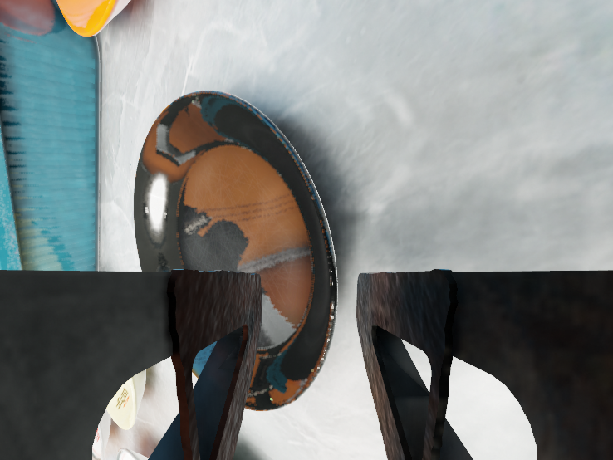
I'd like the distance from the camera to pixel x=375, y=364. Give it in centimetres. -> 6.1 centimetres
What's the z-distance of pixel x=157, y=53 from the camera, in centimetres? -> 16.1 centimetres
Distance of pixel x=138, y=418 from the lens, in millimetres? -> 303 millimetres
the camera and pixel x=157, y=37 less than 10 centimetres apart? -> no
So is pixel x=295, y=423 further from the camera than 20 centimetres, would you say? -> no
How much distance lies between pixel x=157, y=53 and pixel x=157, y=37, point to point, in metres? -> 0.008 metres
